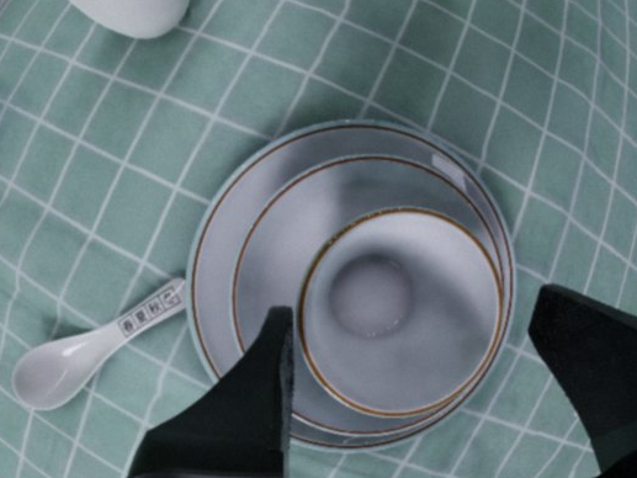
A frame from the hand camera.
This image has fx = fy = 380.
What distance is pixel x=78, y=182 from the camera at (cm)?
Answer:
It's 20 centimeters away.
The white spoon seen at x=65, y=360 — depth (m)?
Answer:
Depth: 0.19 meters.
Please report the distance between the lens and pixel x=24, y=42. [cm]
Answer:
Its depth is about 20 centimeters.
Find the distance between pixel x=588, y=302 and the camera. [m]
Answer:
Around 0.10 meters.
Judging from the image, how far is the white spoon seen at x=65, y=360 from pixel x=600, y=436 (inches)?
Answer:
Roughly 10 inches in a straight line.
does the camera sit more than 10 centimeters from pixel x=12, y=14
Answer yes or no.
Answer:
yes
